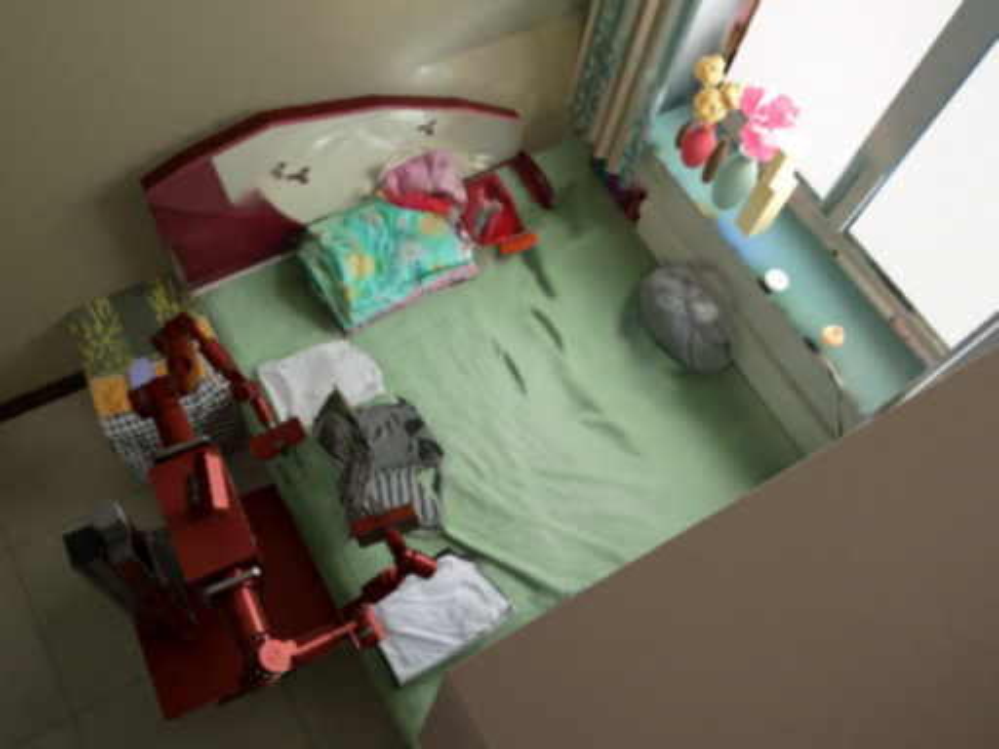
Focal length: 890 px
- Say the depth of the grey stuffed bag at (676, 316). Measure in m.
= 3.01
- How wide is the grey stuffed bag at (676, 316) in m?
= 0.30
